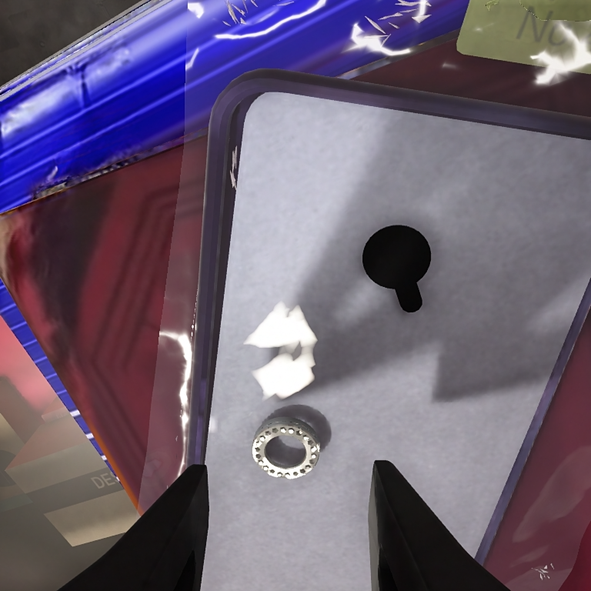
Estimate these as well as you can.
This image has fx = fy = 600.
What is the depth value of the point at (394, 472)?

10.1 cm

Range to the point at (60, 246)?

12.9 cm

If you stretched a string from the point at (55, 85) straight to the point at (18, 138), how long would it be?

1.8 cm

